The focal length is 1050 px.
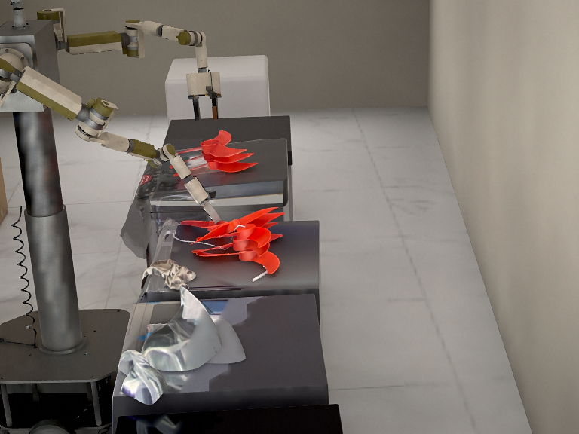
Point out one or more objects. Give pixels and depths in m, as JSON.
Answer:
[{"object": "beige cloth", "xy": [179, 272], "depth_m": 3.502}, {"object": "red fan blade", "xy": [246, 219], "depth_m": 3.695}, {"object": "crumpled wrap", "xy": [145, 377], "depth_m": 2.877}, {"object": "curved grey sheet", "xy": [185, 350], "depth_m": 2.993}]

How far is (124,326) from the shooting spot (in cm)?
428.8

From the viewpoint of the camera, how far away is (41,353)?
4.109 m

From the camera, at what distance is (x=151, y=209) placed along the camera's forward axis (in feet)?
13.178

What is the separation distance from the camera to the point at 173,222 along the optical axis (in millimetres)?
3972

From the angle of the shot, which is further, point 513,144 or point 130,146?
point 513,144

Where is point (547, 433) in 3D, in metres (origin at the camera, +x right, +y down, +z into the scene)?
(0.941, 0.790, 3.815)

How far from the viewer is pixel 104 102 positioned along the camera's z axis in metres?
3.500

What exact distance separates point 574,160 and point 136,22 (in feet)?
6.105

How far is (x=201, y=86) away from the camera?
3993mm

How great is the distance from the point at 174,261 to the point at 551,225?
1.319m

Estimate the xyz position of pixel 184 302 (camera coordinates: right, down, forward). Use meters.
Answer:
(-0.326, 0.265, 3.245)

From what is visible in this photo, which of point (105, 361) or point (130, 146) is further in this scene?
point (105, 361)

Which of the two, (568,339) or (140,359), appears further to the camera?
(568,339)

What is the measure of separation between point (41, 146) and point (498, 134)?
2107 millimetres

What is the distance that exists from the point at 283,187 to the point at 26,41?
1082mm

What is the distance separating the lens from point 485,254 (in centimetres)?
531.5

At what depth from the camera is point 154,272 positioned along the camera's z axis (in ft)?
11.657
